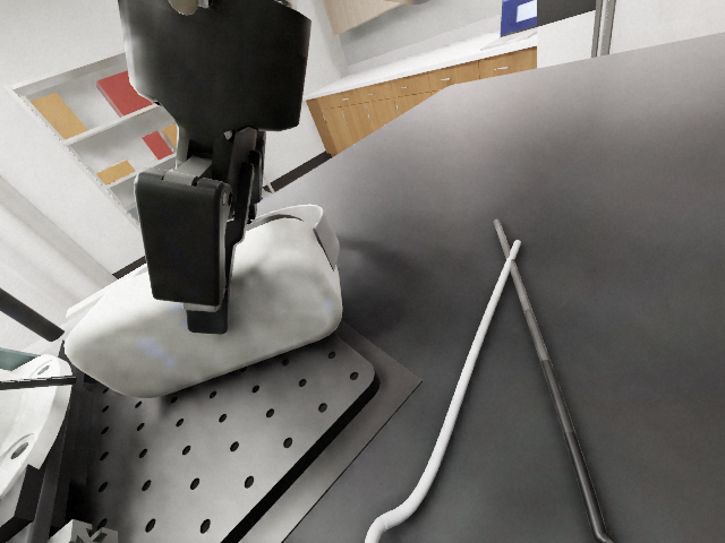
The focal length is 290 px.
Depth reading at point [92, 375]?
Approximately 19.4 centimeters
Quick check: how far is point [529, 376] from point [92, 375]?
Approximately 27.1 centimeters
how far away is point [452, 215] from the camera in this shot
Approximately 30.4 centimeters
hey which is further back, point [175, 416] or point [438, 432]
Point [175, 416]
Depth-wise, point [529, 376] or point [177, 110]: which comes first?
Point [177, 110]
